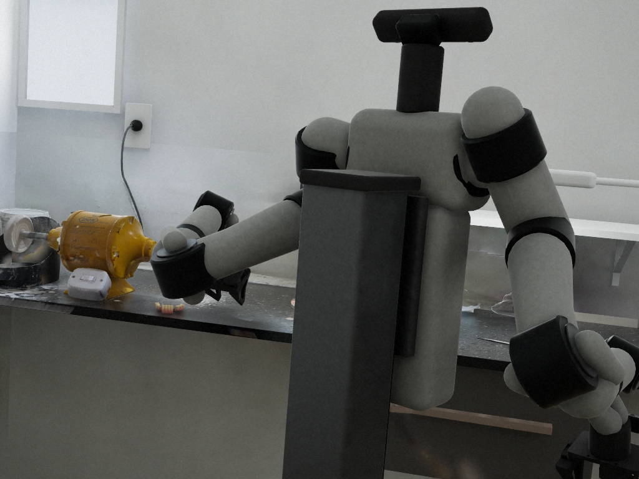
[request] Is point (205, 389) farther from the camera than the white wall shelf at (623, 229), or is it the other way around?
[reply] point (205, 389)
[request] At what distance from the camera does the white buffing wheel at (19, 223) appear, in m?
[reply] 1.91m
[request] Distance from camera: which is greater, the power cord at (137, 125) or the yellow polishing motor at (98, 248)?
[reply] the power cord
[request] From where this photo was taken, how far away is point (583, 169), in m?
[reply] 1.94m
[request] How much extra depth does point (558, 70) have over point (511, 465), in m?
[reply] 0.35m
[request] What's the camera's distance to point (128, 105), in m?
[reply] 2.19m
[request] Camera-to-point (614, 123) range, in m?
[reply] 1.91m
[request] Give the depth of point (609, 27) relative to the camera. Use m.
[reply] 1.89m
